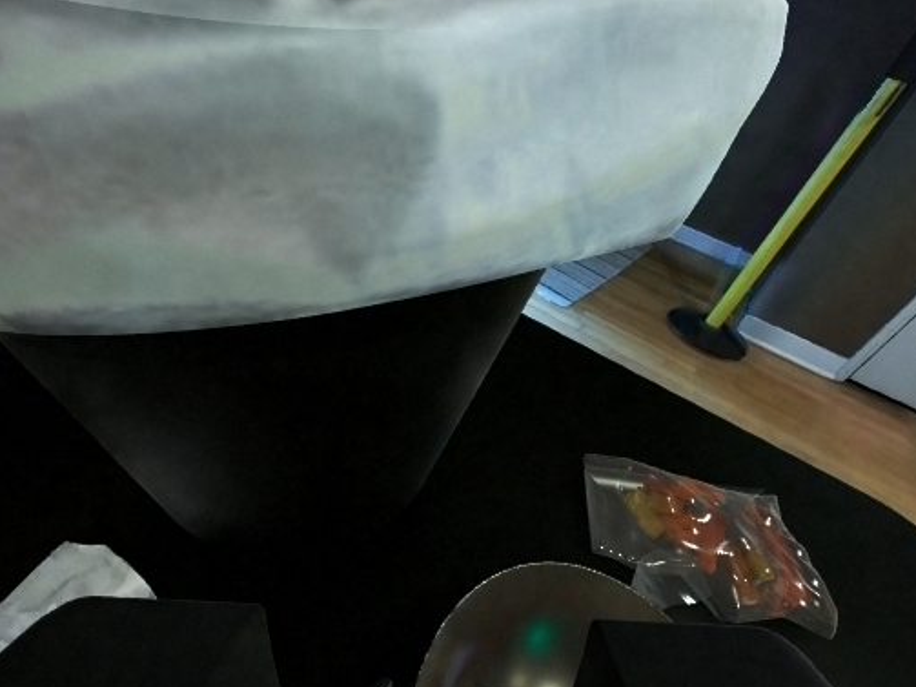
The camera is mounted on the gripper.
What would the clear candy packaging measure tip to tip? (Unit: millimetres)

127

Please report the distance between the lens and the clear candy packaging. (Unit: millimetres)

256

